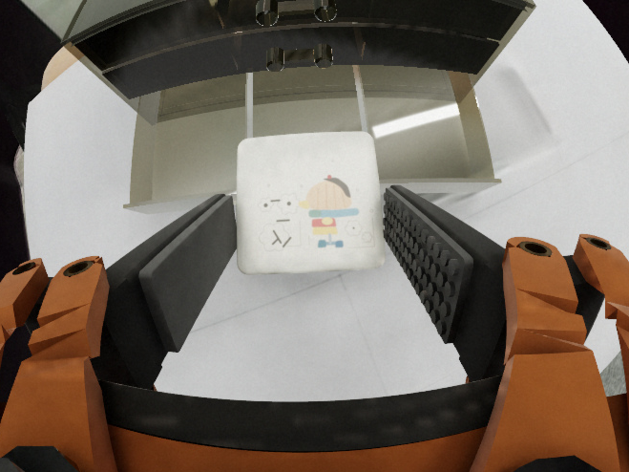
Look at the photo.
- I'd like the distance from the camera to the white square block at [299, 227].
- 0.11 meters
- Tell me the distance between the camera and the spot at pixel [100, 240].
- 0.17 meters
- How far is the spot at pixel [559, 170] from the white square block at [299, 227]?
- 0.22 meters
- From where the camera stands, is the spot at pixel [396, 196] or the spot at pixel [559, 170] closer?
- the spot at pixel [396, 196]
- What depth does the camera see the spot at pixel [178, 284] at?
- 0.06 meters
